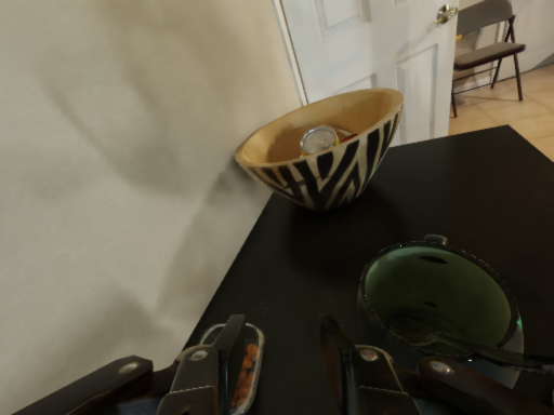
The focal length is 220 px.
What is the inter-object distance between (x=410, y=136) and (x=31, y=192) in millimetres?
1394

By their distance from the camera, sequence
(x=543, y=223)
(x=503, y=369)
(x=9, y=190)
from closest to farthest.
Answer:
(x=503, y=369) < (x=9, y=190) < (x=543, y=223)

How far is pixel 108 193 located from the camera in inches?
9.60

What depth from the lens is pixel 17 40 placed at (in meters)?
0.192

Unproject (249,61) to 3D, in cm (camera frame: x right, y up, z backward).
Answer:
(-6.7, 35.4, -52.2)

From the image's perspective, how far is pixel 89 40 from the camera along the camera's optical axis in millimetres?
238

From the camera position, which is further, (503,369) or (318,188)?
(318,188)

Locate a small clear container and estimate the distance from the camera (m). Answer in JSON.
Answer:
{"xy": [249, 339], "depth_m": 0.276}

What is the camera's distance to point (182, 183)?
329mm

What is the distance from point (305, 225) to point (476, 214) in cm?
25.5

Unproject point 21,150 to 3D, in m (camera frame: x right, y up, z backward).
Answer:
(-0.224, 0.050, -0.189)

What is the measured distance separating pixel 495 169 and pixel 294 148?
354mm

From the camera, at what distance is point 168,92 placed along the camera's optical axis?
0.319 m

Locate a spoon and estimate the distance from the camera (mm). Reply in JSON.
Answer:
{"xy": [528, 363], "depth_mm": 84}

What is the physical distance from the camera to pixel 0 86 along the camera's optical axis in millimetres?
181

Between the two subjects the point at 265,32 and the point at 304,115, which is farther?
the point at 265,32

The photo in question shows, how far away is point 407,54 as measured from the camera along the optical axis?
0.948 m

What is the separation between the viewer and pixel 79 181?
0.222m

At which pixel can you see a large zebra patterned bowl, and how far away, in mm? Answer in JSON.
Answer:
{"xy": [358, 114], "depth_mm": 465}

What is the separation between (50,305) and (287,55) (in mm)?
895
